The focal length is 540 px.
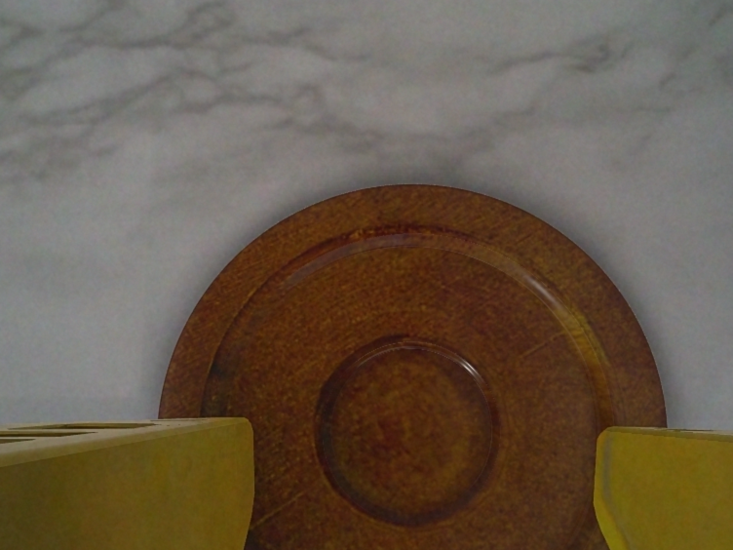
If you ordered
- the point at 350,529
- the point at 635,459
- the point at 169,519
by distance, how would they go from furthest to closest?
the point at 350,529, the point at 635,459, the point at 169,519

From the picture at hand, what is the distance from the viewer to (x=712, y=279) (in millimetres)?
129

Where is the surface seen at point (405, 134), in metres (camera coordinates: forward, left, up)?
(0.132, -0.010, 0.035)

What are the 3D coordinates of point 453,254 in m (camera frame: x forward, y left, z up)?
(0.121, -0.020, 0.005)

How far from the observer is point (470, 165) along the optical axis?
0.431 feet

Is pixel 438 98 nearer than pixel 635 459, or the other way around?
pixel 635 459

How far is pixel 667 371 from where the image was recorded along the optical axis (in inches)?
4.99

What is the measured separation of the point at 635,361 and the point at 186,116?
0.389 feet

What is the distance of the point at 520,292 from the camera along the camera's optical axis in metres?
0.12

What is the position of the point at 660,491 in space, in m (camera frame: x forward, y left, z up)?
(0.064, -0.035, -0.026)

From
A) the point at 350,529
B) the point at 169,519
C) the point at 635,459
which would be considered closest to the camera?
the point at 169,519

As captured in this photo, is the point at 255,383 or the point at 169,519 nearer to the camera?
the point at 169,519

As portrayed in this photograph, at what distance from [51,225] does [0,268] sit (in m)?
0.02

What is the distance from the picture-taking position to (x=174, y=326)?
0.13m

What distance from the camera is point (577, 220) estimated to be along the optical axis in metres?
0.13

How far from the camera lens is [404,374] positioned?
0.12 metres

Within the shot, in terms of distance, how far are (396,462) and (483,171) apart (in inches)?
2.81

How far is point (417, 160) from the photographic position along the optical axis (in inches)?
5.17

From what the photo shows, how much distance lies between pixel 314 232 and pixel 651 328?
0.272ft

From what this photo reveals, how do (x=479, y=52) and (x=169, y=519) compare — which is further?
(x=479, y=52)

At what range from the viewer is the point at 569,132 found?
0.434ft

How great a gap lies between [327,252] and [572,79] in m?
0.08
